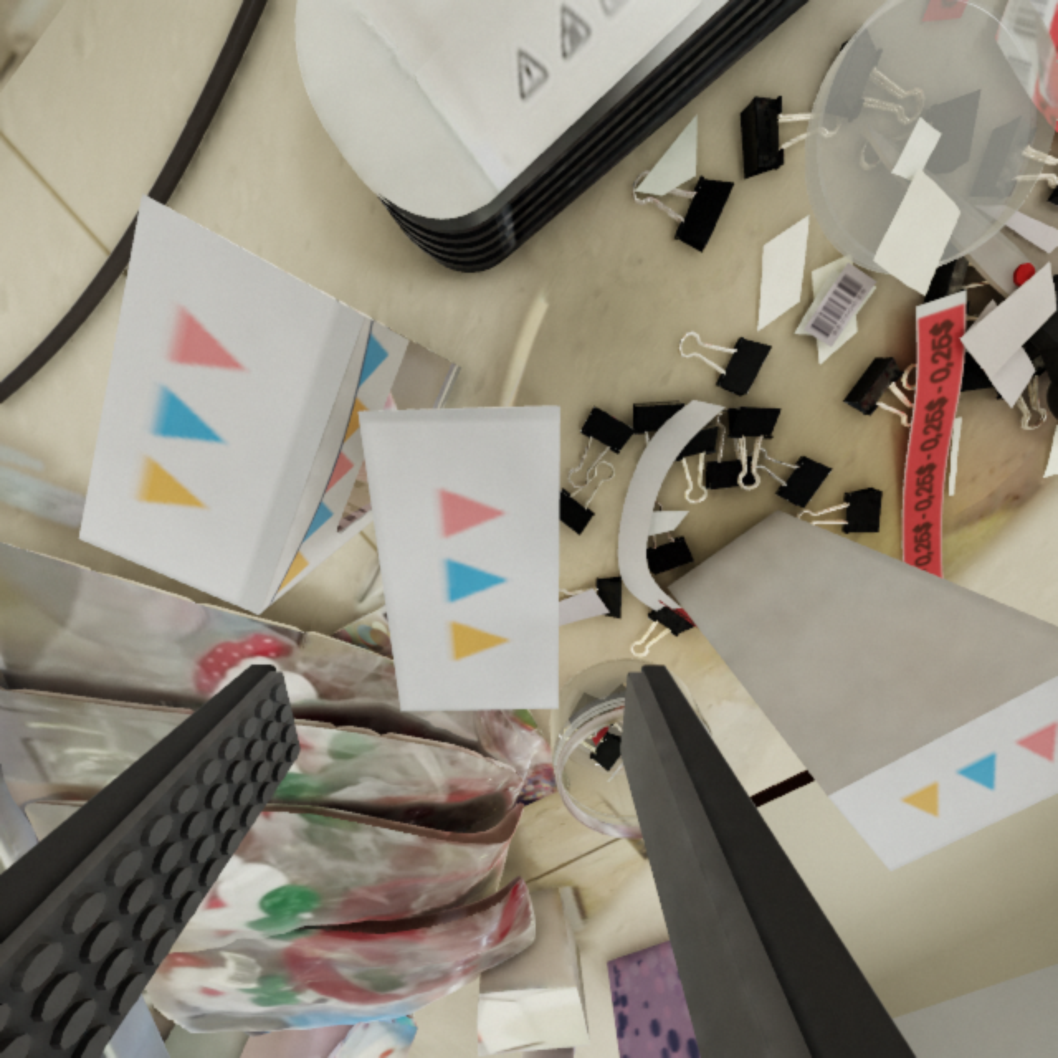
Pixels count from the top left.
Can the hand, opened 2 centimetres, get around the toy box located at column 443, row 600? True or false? false
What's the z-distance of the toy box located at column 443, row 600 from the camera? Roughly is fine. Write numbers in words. ten centimetres
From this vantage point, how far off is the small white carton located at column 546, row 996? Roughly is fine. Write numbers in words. twenty-eight centimetres
